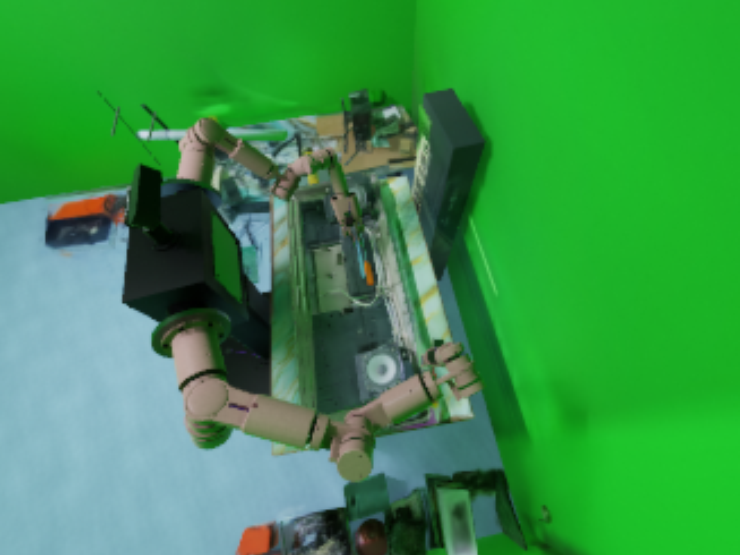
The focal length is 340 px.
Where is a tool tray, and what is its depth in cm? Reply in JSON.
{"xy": [311, 540], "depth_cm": 143.0}
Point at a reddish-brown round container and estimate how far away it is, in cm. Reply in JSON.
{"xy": [365, 540], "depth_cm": 149.1}
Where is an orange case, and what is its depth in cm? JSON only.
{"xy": [247, 547], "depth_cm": 139.3}
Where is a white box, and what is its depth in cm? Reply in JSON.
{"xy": [458, 515], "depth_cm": 108.8}
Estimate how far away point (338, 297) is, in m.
1.230
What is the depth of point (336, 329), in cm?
113.1
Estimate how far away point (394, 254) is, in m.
1.270
